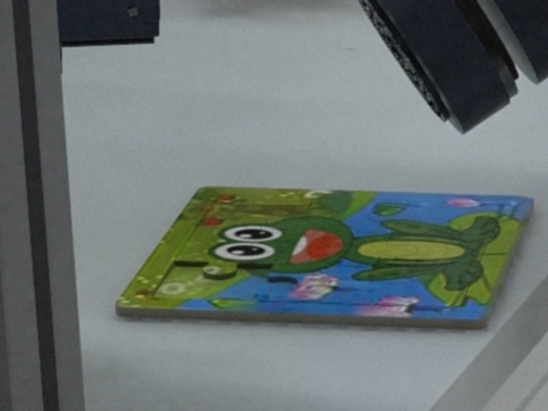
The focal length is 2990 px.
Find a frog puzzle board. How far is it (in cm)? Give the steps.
Pixel: (204, 300)
Edges: (152, 252), (512, 263)
Size in pixels = √((512 − 152)² + (263 − 252)²) = 360 px
Actual size ≈ 15.0 cm
Distance from the camera = focal length × actual size ÷ size in pixels = 2990 × 15.0 ÷ 360 = 124.6 cm
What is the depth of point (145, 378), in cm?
112.5
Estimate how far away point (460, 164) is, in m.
1.355
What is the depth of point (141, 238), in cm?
127.2
